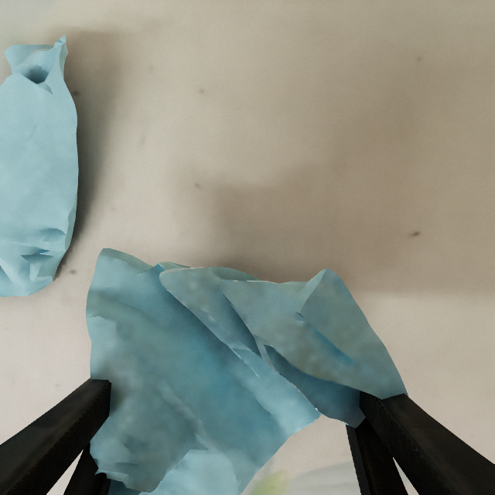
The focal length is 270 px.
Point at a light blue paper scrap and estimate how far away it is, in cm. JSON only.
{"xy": [261, 366], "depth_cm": 8.4}
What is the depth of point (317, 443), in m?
0.123
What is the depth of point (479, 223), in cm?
10.8
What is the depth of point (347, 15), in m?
0.097
